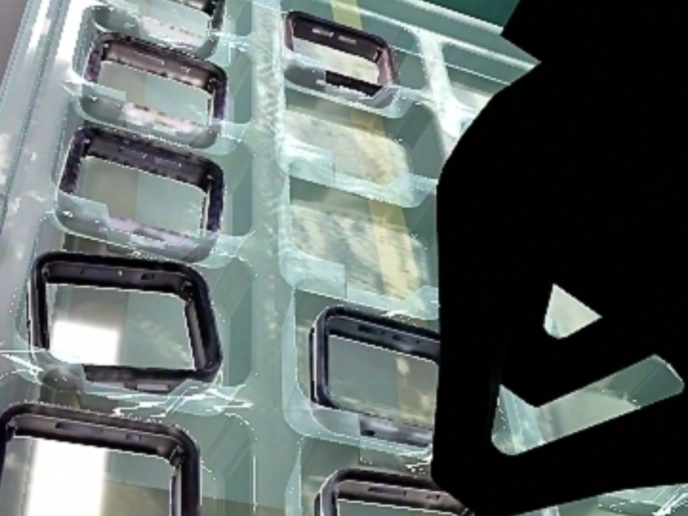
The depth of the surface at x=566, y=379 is 0.214 meters.
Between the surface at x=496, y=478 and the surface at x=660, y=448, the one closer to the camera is the surface at x=660, y=448.
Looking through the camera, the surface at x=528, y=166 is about 0.134 meters away.
